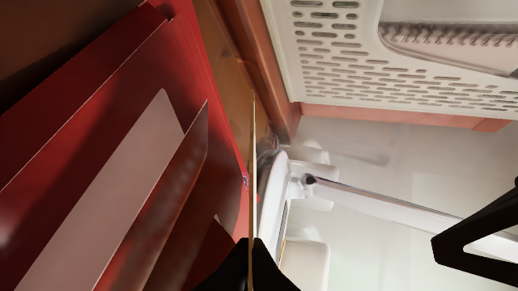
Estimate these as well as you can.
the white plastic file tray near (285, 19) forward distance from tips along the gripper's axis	6.8 inches
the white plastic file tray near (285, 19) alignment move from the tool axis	1.0 inches to the right and 3.5 inches up
